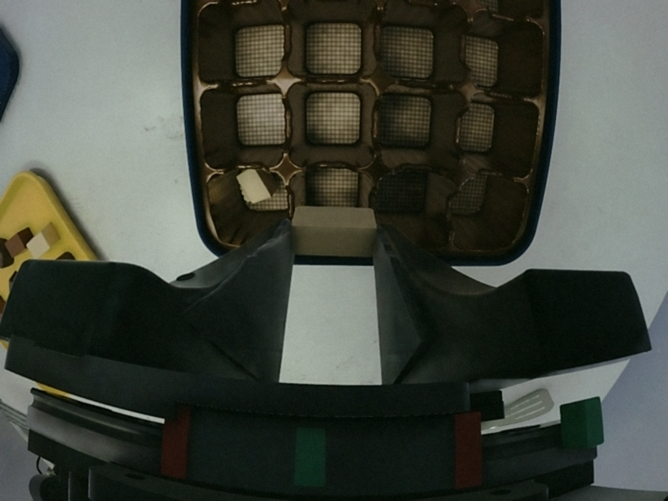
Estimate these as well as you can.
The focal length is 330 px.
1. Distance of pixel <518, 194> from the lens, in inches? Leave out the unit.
6.6
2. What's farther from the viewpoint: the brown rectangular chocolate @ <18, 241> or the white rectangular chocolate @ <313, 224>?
brown rectangular chocolate
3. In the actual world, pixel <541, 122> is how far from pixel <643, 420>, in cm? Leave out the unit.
47.9
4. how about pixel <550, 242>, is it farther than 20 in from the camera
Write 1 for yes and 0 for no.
0
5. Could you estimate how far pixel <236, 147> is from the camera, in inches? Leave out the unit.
7.6
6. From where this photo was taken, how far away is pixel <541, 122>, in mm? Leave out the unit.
142
